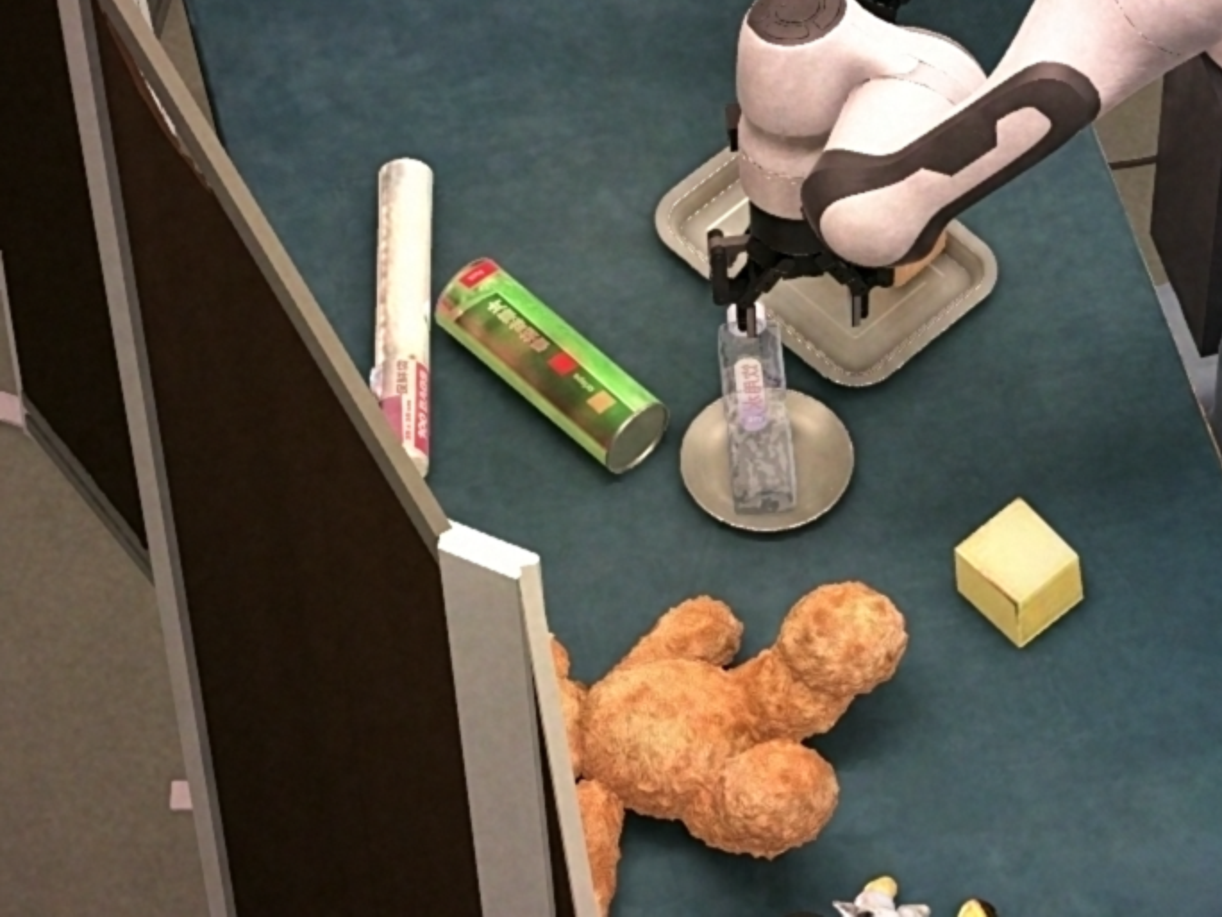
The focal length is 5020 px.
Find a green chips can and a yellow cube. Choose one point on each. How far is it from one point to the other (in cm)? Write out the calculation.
Green chips can: pixel (493, 324), depth ≈ 387.0 cm
Yellow cube: pixel (1044, 571), depth ≈ 373.0 cm
Difference across the image ≈ 45.4 cm
Depth difference = 387.0 - 373.0 = 14.0 cm
Total distance = √(difference across the image² + depth difference²) = √(45.4² + 14.0²) = 47.5 cm
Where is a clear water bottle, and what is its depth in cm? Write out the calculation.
Location: (767, 419)
Edges: (727, 420), (789, 414)
Size in the image = √((789 - 727)² + (420 - 414)²) = 62 px
Actual size ≈ 4.8 cm
Distance from the camera = focal length × actual size / size in the image = 5020 × 4.8 / 62 = 388.6 cm
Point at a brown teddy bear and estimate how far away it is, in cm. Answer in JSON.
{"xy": [738, 787], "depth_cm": 355.1}
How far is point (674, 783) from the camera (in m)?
3.612
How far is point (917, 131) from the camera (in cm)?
347.5
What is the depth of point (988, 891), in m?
3.644
